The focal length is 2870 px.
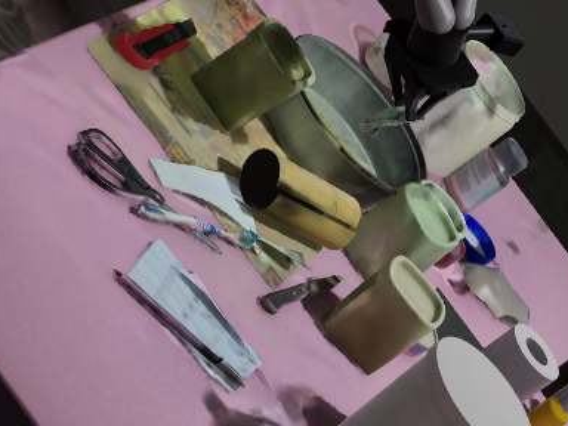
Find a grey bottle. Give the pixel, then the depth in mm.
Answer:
(481,176), 3544 mm

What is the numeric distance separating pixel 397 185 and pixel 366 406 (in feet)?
2.101

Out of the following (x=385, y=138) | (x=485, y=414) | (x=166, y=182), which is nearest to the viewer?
(x=485, y=414)

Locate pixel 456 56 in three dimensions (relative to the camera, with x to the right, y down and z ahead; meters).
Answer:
(0.183, -0.165, 3.039)

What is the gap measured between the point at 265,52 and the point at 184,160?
172 millimetres

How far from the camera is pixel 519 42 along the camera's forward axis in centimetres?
308.8

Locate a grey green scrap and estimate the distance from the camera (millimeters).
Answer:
(383, 119), 3113 millimeters

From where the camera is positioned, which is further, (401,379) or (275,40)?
(275,40)

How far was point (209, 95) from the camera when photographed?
10.394ft

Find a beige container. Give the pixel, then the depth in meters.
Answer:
(385, 302), 3.036 meters

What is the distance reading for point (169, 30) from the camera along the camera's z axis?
3.169 metres

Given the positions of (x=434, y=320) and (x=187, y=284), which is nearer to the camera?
(x=187, y=284)

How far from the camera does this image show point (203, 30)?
129.42 inches

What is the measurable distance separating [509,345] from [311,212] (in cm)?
32.7

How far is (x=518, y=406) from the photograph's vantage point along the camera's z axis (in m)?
2.809

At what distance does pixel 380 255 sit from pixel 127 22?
1.260ft

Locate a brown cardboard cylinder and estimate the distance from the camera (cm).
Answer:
[269, 170], 313.5 cm

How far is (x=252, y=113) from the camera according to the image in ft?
10.358

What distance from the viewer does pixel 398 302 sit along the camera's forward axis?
9.944ft

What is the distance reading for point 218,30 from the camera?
3320 mm

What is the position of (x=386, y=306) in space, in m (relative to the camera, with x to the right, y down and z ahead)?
(0.109, 0.100, 3.037)

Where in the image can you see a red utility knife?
(147, 43)
